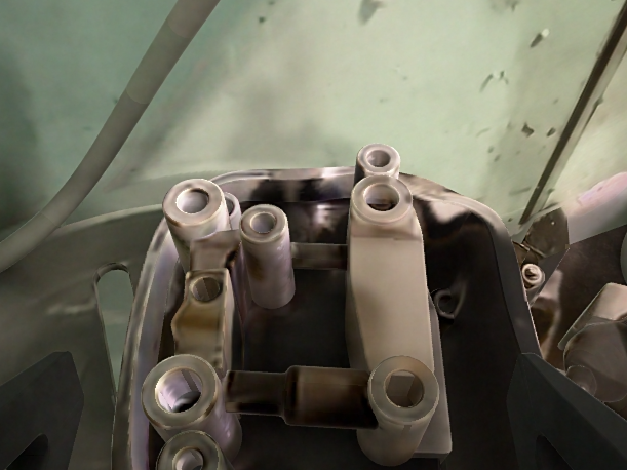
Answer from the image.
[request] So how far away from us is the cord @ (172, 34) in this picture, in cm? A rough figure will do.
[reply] Looks like 16 centimeters.
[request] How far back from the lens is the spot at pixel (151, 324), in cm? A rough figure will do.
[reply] The depth is 16 centimeters.
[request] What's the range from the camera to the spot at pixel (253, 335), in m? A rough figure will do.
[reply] 0.17 meters.
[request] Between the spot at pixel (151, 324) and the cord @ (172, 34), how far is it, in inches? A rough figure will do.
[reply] Close to 3 inches.
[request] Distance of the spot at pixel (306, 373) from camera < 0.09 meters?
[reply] no
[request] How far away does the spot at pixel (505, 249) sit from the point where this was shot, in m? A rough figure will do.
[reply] Estimated at 0.17 meters.
